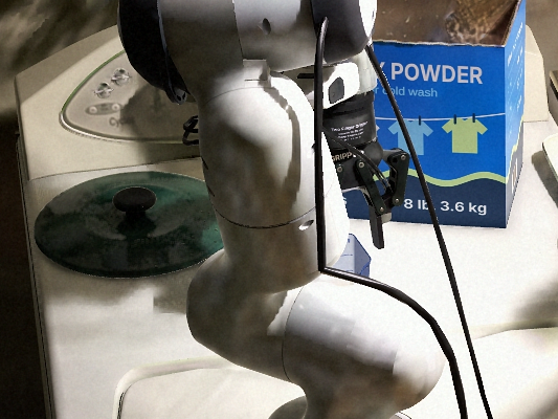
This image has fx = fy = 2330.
**Question:** which one is more distant the surface at (310, 307) or the surface at (123, 161)
**Answer:** surface at (123, 161)

**Question:** Where along the depth axis is the dark green round lid at (97, 239), counting from the camera in m? Roughly is fine.
**Answer:** 2.7

**Question:** What's the z-distance of the surface at (170, 23) from the camera in m? Roughly is fine.
**Answer:** 1.9

**Question:** the surface at (5, 270) or the surface at (117, 221) nearer to camera
**Answer:** surface at (117, 221)

**Question:** Which is the far one, the surface at (381, 364) or the surface at (493, 394)?
**Answer:** surface at (493, 394)

**Question:** how far is it the dark green round lid at (97, 239) to the surface at (5, 270)
Report lengths in m. Roughly is fine.
**Answer:** 0.7

**Question:** what's the real distance the surface at (493, 394) to the surface at (310, 307)
Report lengths in m. Roughly is fine.
**Answer:** 0.5

